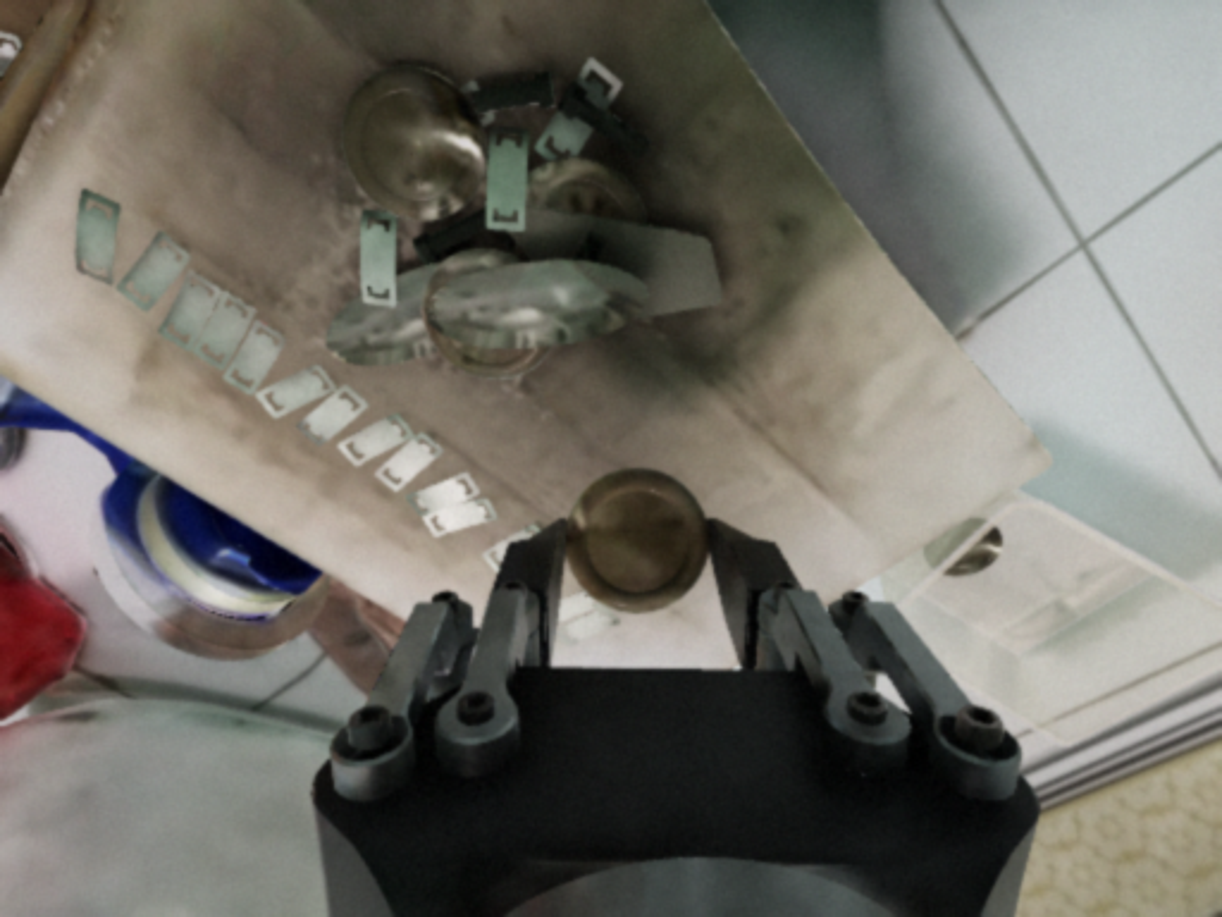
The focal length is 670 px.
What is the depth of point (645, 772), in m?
0.087
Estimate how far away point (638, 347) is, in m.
0.228
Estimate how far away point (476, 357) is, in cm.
22.1
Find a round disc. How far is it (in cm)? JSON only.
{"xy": [626, 517], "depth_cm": 19.3}
